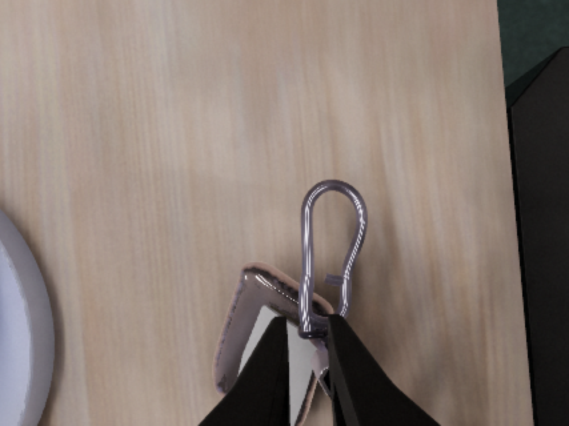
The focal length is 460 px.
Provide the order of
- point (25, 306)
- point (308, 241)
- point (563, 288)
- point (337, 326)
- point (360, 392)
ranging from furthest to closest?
1. point (563, 288)
2. point (25, 306)
3. point (308, 241)
4. point (337, 326)
5. point (360, 392)

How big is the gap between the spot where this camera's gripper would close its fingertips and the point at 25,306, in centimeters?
13.9

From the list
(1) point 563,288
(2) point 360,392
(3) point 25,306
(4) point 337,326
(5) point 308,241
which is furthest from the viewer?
(1) point 563,288

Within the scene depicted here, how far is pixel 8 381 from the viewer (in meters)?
0.195

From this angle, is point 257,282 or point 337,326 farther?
point 257,282

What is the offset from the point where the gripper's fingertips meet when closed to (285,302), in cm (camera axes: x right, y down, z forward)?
(-0.5, 0.1, 4.6)

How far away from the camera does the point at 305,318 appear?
138 mm

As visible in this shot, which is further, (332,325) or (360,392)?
(332,325)

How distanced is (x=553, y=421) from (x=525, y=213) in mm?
238

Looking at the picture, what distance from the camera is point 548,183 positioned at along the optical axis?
1.646 feet

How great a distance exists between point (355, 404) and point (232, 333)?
4.24 inches

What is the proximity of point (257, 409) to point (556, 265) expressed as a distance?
535mm

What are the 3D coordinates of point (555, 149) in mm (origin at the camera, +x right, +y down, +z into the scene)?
(305, -71, 501)

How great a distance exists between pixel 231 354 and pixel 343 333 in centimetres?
9.2

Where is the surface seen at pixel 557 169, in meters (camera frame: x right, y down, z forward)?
(0.308, -0.049, 0.500)

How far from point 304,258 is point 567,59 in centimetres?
50.9

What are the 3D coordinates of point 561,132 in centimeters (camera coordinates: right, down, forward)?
(31.2, -9.1, 50.0)

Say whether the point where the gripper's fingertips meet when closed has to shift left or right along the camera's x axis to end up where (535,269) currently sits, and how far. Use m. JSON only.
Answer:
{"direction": "right", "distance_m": 0.278}

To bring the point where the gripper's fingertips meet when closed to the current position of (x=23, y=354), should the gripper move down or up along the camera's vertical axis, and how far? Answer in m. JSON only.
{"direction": "down", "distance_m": 0.030}

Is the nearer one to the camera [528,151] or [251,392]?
[251,392]

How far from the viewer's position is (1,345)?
19.5 centimetres

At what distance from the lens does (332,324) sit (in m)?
0.098

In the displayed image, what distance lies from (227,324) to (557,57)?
20.19 inches

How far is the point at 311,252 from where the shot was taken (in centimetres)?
14.2

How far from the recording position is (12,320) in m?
0.195

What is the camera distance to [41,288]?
0.203 metres

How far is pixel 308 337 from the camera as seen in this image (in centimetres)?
13.3
